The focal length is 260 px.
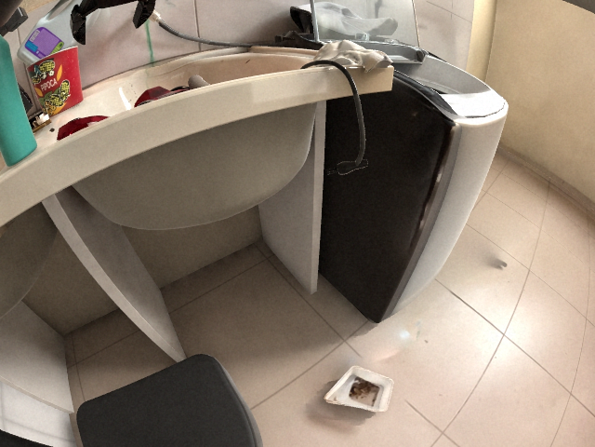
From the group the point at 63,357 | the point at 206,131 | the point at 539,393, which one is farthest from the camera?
the point at 63,357

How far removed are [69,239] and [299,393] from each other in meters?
0.871

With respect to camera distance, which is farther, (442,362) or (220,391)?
(442,362)

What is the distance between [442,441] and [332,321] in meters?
0.693

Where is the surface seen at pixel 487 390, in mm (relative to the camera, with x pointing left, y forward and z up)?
(-787, 732, -691)

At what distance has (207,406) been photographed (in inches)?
22.71

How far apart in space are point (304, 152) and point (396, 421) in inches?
37.31

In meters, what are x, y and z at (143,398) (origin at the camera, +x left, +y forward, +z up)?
(0.457, 0.567, -0.518)

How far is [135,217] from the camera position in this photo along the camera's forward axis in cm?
41.8

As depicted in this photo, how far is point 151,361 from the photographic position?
886 millimetres

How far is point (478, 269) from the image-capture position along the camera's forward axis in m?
1.205

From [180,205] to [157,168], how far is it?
9.7cm

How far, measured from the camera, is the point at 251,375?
2.882ft

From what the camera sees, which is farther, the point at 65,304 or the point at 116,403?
the point at 65,304

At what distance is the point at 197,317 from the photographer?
3.491 ft

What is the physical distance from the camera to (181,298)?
1.133m

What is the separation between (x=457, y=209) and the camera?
0.709 metres

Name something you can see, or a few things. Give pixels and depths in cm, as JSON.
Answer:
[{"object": "red printed bucket", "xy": [54, 84], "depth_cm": 38.7}, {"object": "white plastic tub", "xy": [361, 386], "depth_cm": 83.4}, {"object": "grey hose", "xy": [173, 33], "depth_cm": 58.3}, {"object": "white rag", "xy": [357, 55], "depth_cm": 39.8}]
